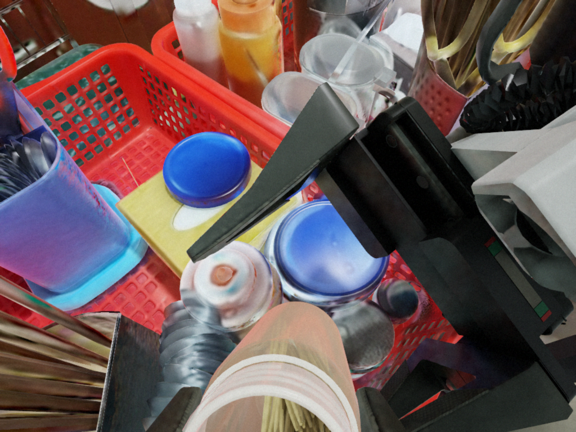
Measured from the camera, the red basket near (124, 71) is 44.1 centimeters away.
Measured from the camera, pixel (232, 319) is 21.1 centimeters away.
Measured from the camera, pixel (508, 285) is 12.7 centimeters away.
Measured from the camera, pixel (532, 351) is 12.4 centimeters away.
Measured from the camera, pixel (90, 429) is 16.4 centimeters away.
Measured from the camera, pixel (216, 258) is 22.2 centimeters away.
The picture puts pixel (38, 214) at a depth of 28.6 centimeters.
